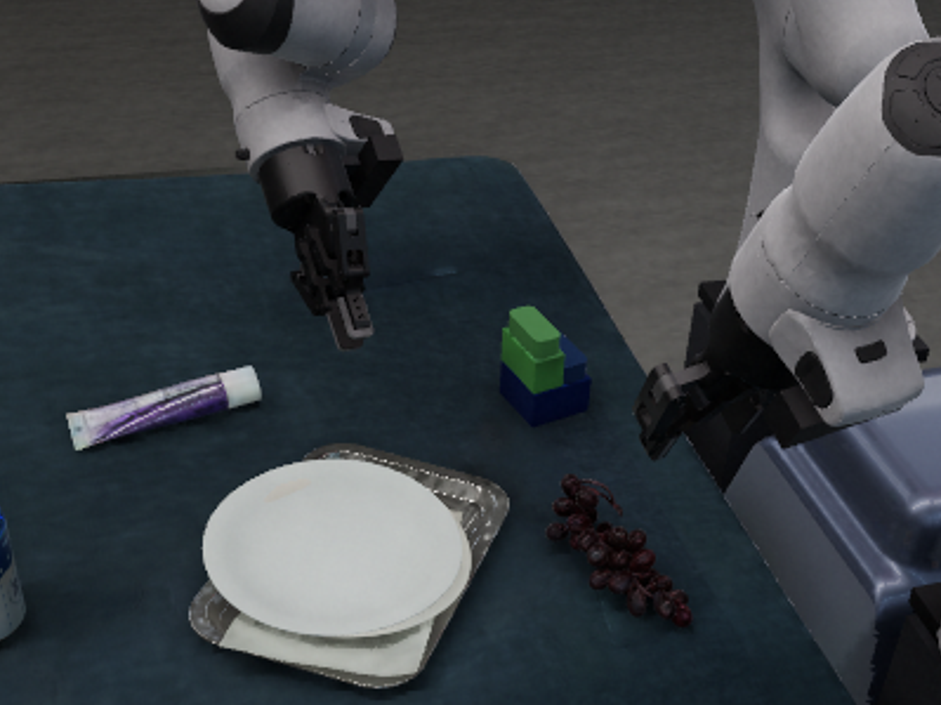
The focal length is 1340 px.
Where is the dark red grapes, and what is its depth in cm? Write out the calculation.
Position in the image: (616, 545)
Opposite edges: (563, 497), (679, 626)
Size in pixels = sqrt((679 - 563)^2 + (626 - 497)^2) = 173 px
Physical size: about 15.1 cm
Depth = focal length * physical size / size in pixels = 1340 * 15.1 / 173 = 117.0 cm
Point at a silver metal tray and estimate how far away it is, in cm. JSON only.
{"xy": [489, 503], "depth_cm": 117.7}
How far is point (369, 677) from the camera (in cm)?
99.8
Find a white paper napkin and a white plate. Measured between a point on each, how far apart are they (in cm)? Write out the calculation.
White paper napkin: at (265, 640), depth: about 100.4 cm
White plate: at (333, 545), depth: about 110.4 cm
Offset across the image: about 6.9 cm
Depth offset = 110.4 - 100.4 = 10.0 cm
Distance = sqrt(offset across the image^2 + depth offset^2) = sqrt(6.9^2 + 10.0^2) = 12.1 cm
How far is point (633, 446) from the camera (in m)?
1.277
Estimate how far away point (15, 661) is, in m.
0.990
